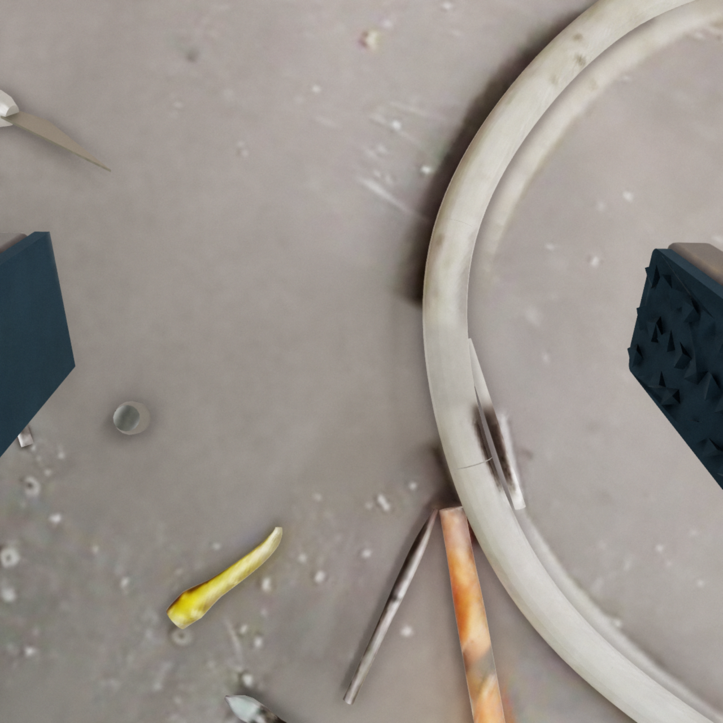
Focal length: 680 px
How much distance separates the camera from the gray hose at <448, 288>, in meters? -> 0.136
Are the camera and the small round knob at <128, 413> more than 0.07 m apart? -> yes
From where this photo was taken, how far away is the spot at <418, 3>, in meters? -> 0.154
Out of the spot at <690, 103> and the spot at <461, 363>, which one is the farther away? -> spot at <690, 103>
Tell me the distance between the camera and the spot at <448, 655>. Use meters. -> 0.144
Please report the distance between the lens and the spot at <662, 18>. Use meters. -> 0.158
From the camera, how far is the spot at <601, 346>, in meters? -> 0.151
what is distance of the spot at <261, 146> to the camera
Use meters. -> 0.150
